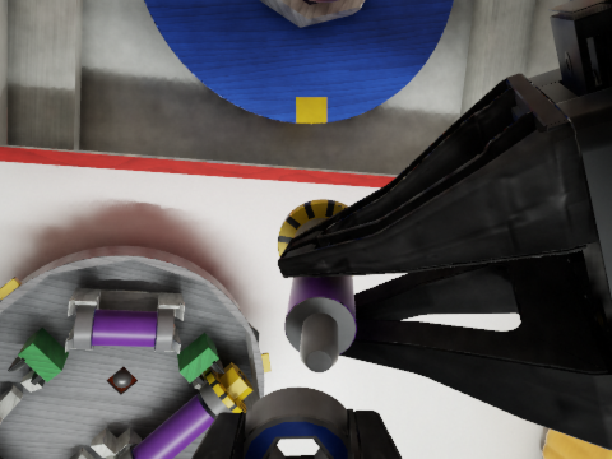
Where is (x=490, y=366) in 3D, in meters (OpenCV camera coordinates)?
(0.041, 0.031, 0.115)

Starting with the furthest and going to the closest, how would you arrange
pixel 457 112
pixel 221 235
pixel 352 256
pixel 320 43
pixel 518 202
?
pixel 457 112, pixel 221 235, pixel 320 43, pixel 352 256, pixel 518 202

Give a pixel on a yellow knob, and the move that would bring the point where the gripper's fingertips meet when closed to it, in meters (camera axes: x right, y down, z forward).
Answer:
(235, 384), offset (-0.036, 0.044, 0.177)

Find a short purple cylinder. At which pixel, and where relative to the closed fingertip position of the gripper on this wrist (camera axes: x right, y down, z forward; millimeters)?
(119, 329), offset (-91, 10, 154)

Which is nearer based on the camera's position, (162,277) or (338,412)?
(338,412)

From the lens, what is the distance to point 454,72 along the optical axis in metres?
0.329

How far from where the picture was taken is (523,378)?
112mm

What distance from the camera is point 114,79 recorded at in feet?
0.893

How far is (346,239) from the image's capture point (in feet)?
0.436

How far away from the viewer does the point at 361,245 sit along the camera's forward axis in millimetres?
120

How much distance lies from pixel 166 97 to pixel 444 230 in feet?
0.712

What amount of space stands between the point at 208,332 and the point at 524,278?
198 millimetres

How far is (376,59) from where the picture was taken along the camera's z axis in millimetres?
284

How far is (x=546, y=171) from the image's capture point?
0.089 metres

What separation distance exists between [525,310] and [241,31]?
0.201 metres

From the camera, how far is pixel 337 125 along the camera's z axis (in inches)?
12.28

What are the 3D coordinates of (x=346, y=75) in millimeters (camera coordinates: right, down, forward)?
(22, -84, 280)

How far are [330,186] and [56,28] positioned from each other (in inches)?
6.70

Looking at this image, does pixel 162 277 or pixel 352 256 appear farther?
pixel 162 277
